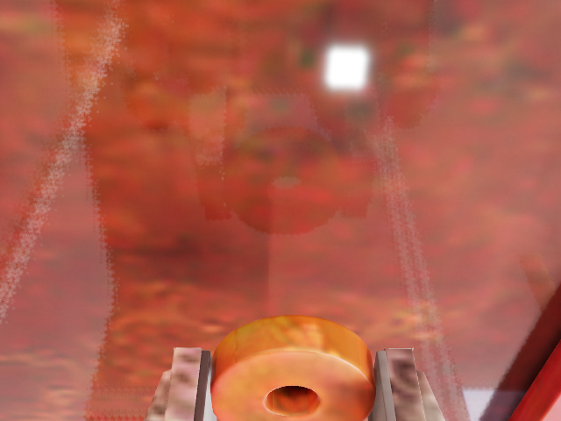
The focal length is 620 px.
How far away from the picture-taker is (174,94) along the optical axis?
110 millimetres

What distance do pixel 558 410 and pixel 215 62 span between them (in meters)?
0.124

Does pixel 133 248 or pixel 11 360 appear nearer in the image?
pixel 133 248

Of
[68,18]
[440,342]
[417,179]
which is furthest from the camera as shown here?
[440,342]

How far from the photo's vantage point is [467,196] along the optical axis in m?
0.126

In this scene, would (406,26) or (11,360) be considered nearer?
(406,26)

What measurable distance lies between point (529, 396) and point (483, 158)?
8.2 centimetres

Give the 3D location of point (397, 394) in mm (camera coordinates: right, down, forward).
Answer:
(19, 31, 103)

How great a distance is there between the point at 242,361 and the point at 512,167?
6.4 cm

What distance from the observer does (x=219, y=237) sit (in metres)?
0.132

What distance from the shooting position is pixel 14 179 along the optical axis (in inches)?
4.79

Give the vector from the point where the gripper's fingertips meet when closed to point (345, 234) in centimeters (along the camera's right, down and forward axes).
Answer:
(1.2, -2.7, 1.5)

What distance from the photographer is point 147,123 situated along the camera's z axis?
11.4cm

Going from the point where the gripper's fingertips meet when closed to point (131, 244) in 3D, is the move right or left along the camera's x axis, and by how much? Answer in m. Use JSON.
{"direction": "left", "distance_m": 0.034}

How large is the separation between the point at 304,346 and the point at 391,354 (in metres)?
0.017

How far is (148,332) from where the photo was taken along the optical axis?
15.3 centimetres

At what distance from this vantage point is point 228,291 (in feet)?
0.470

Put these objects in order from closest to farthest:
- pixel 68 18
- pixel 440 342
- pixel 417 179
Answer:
pixel 68 18
pixel 417 179
pixel 440 342

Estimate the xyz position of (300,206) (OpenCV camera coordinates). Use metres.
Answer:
(0.004, -0.001, 0.127)

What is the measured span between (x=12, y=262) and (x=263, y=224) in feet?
0.184

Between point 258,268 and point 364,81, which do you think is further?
point 258,268

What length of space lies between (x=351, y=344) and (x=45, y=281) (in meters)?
0.073

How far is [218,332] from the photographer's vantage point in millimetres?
153

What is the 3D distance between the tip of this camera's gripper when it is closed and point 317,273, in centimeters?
2.9

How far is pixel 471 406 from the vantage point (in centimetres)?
17.6

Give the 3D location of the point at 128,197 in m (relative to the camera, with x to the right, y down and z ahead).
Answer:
(-0.031, -0.003, 0.125)
